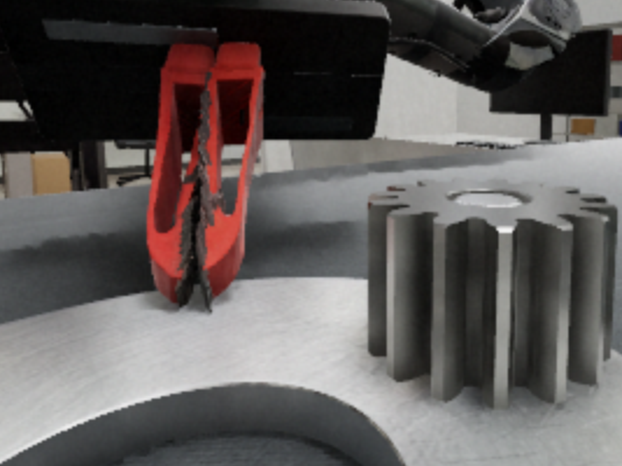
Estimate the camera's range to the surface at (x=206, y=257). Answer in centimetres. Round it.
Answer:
11
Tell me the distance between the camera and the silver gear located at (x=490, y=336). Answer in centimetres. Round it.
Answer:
6
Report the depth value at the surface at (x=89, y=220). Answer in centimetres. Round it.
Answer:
23
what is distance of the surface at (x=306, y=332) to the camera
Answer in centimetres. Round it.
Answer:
10
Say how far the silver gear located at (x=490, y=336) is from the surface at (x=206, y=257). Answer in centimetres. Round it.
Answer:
6
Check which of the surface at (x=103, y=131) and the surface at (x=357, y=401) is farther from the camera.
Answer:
surface at (x=103, y=131)
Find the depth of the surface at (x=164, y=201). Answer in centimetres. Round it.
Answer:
13
